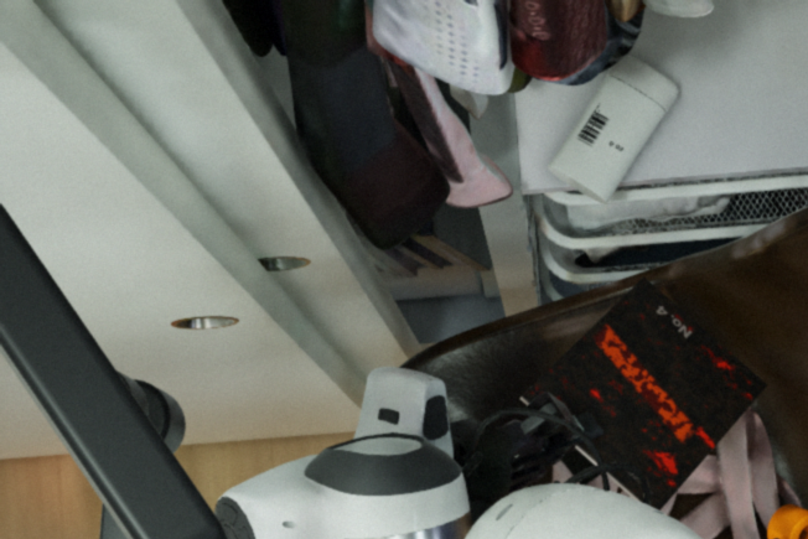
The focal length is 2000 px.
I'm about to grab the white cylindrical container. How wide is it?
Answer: ~6 centimetres.
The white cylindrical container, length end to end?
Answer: ~12 centimetres.
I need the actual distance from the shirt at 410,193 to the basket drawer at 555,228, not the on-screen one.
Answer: ~48 centimetres.
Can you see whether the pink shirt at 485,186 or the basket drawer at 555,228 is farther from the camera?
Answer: The basket drawer.
